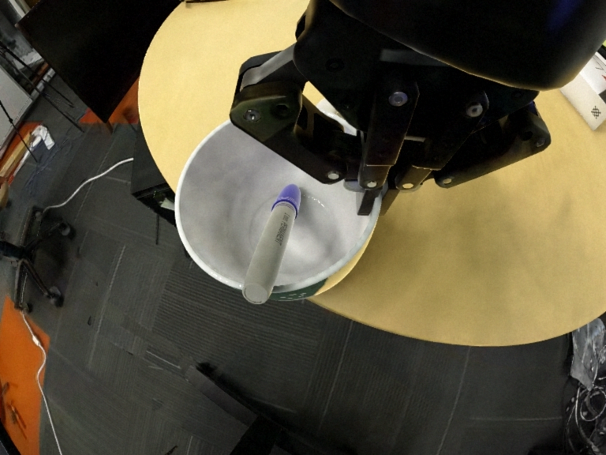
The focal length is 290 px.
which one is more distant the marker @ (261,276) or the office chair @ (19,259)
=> The office chair is further.
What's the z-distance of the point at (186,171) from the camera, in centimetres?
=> About 16.3 cm from the camera.
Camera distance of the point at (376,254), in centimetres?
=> 23.0 cm.
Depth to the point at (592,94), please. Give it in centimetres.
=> Depth: 22.8 cm.
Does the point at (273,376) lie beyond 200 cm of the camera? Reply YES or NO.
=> NO
